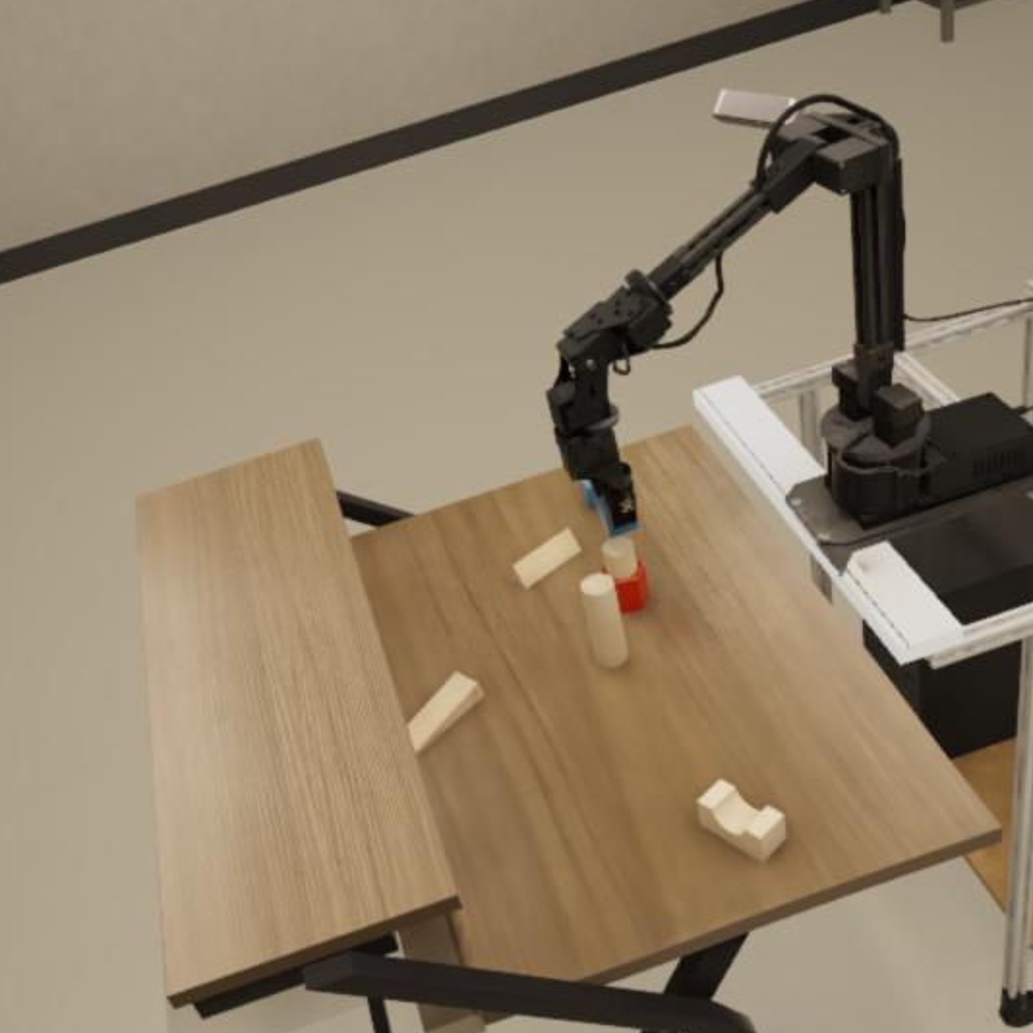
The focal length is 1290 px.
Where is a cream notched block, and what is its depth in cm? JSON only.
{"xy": [765, 826], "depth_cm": 97.3}
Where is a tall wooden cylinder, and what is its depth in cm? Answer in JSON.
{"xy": [606, 616], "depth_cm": 114.3}
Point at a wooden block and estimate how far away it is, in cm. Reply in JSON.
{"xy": [426, 724], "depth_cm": 116.6}
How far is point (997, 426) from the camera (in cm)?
126.3
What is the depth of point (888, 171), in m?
1.034
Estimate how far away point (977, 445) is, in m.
1.245
